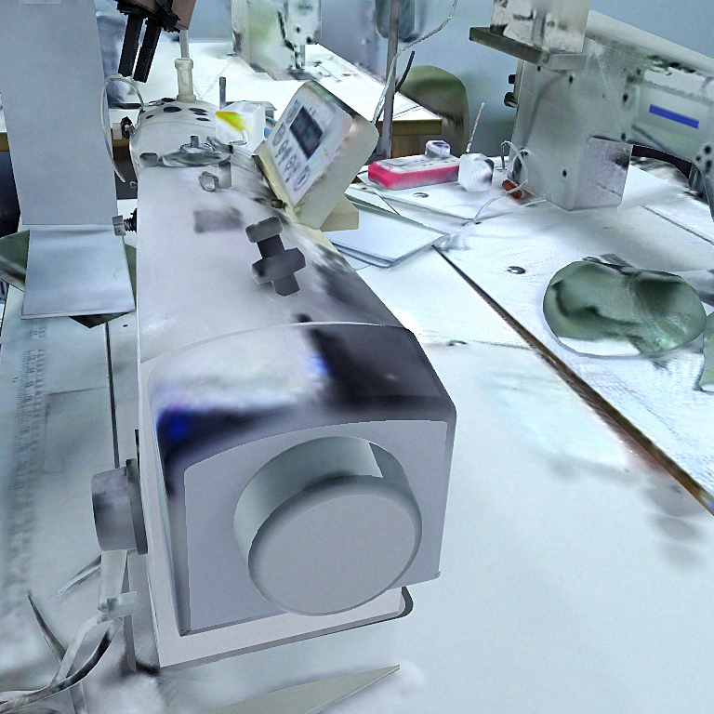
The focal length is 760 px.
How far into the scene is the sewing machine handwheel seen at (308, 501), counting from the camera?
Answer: 28.4 centimetres
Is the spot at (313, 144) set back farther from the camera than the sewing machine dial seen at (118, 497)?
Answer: Yes
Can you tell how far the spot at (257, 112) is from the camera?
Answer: 60.3 centimetres
